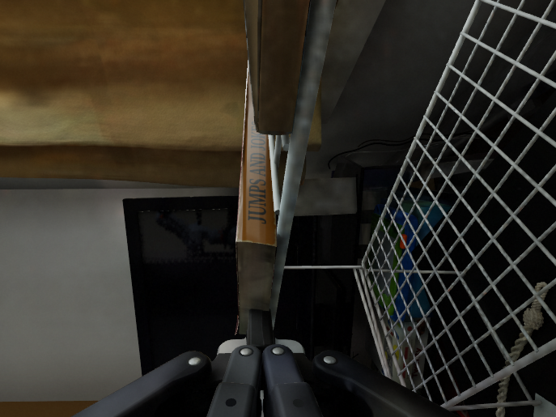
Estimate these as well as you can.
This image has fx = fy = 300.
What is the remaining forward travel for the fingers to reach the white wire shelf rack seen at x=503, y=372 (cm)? About 6.6 cm along the axis.
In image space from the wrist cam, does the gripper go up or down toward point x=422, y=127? It has to go up to point at point x=422, y=127.
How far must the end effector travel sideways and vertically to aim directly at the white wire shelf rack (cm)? Go 19.7 cm right and 8.1 cm down.
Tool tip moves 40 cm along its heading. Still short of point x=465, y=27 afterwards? No
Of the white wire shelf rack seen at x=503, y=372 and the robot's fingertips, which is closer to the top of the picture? The robot's fingertips are closer to the top edge than the white wire shelf rack seen at x=503, y=372.
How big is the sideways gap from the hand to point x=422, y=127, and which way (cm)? Should be 19.2 cm right.
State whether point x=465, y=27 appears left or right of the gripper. Right, judging by the image.
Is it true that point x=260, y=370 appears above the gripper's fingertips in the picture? No.
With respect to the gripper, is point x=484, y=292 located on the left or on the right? Going by the photo, right.
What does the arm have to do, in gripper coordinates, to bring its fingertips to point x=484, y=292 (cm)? Measured from the fingertips in the end effector's frame, point x=484, y=292 lies 19.5 cm right, 2.5 cm down and 9.6 cm forward.
